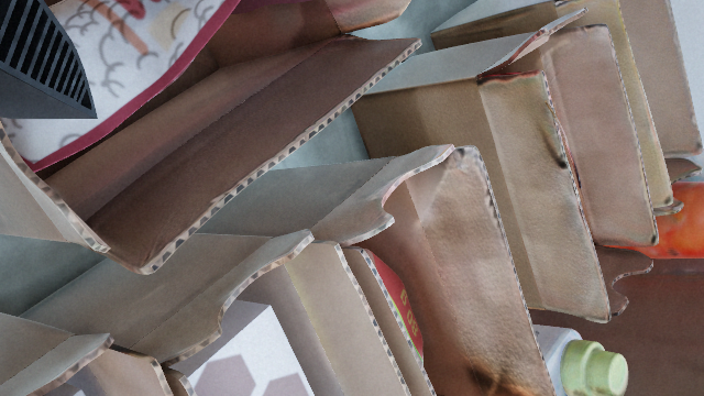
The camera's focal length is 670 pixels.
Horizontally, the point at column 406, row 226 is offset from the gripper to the right.
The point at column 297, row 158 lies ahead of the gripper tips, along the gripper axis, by 38.6 cm.
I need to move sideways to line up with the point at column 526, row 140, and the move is 16.7 cm to the right.
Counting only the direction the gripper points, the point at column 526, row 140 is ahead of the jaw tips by 34.0 cm.
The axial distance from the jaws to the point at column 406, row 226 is 30.3 cm.
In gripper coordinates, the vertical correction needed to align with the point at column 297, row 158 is 7.7 cm up.
